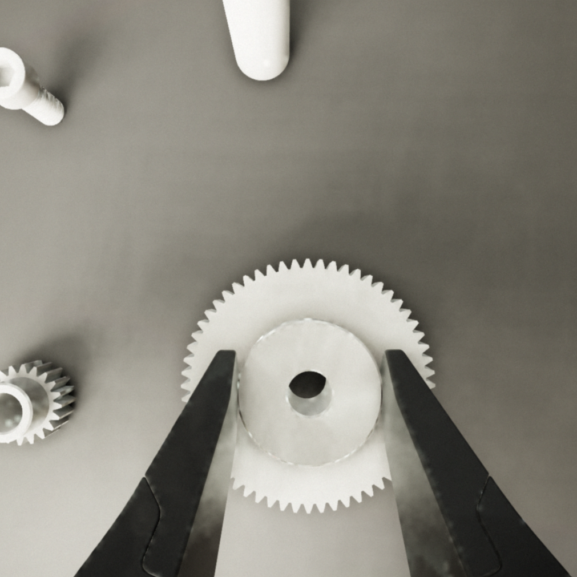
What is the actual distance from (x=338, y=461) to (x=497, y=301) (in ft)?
0.23

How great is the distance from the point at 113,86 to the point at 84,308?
0.07 meters

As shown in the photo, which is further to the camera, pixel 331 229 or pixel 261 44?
pixel 331 229

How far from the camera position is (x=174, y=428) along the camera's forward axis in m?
0.10

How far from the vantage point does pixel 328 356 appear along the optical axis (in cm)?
11.9

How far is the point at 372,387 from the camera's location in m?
0.12

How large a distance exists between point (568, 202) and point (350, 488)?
0.10 metres

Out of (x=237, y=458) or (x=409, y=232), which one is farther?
(x=409, y=232)

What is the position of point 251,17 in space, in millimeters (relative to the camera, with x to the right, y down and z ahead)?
(-8, -62, 120)

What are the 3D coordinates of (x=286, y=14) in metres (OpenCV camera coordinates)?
(0.000, -0.066, 0.127)

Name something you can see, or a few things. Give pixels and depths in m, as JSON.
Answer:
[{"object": "screw", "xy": [19, 77], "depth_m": 0.128}, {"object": "small gear", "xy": [32, 399], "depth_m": 0.137}]

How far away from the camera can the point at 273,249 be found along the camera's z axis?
156 millimetres

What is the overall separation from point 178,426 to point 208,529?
19mm

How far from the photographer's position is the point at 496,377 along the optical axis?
15.6 cm

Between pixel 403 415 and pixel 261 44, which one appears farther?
pixel 261 44

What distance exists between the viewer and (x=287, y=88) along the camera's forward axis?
0.16m

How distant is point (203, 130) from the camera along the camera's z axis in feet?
0.51

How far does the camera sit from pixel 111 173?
156mm
